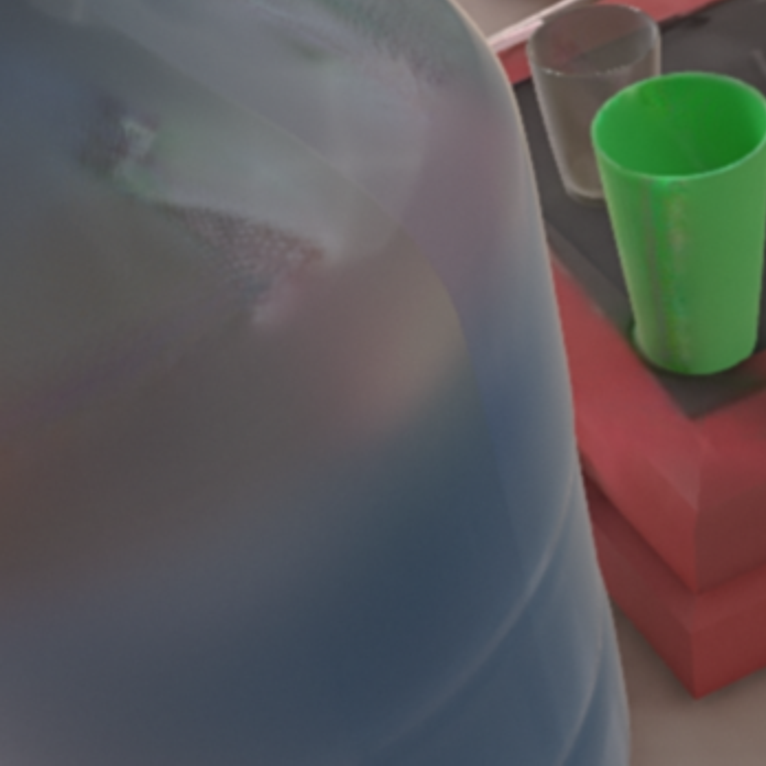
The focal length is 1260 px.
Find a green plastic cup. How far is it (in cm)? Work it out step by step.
Pixel: (718, 166)
Opposite edges: (683, 73), (683, 373)
Apparent span = 373 − 73 = 300 px
Actual span ≈ 13.9 cm
Distance from the camera = focal length × actual span / apparent span = 1260 × 13.9 / 300 = 58.4 cm
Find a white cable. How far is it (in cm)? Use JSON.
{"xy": [505, 40], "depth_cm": 80.9}
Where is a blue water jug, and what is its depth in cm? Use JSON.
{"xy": [311, 408], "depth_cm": 27.8}
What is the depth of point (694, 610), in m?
0.555
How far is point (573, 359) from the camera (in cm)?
61.1
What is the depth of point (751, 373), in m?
0.580
